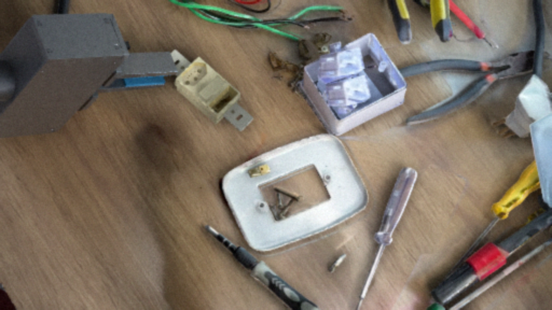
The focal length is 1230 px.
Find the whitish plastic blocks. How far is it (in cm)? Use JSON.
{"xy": [349, 64], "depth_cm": 116.9}
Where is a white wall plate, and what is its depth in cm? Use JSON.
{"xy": [355, 194], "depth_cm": 119.3}
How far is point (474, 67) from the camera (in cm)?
124.4
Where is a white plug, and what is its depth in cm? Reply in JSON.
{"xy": [540, 98], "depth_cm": 119.5}
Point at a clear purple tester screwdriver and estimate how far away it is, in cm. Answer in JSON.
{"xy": [397, 207], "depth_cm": 117.8}
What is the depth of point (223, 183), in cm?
117.9
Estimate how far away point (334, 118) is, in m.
1.166
